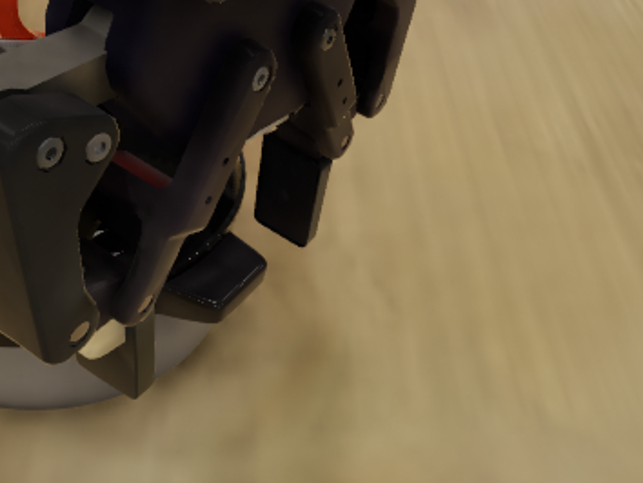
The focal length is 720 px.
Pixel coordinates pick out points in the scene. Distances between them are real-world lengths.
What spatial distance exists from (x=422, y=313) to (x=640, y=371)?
0.101m

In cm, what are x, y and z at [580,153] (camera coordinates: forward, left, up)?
(41.2, -15.1, 5.2)

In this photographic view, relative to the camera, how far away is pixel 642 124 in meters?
0.446

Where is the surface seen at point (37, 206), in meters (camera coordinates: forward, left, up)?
(0.123, 0.044, 0.005)

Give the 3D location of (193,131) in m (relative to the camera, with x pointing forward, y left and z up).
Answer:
(0.154, 0.025, 0.022)

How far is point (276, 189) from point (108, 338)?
0.087 metres

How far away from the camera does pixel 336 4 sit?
18.0 cm

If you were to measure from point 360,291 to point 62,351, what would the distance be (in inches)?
6.88

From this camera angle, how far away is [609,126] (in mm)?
438

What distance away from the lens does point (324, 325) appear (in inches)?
11.63

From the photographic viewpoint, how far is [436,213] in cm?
35.5

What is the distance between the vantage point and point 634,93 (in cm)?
47.2

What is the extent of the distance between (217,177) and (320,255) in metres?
0.167

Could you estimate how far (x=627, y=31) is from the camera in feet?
1.755

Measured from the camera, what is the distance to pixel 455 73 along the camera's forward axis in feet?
1.476

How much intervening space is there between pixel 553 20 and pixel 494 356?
0.325m

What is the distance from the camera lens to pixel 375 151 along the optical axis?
0.382m
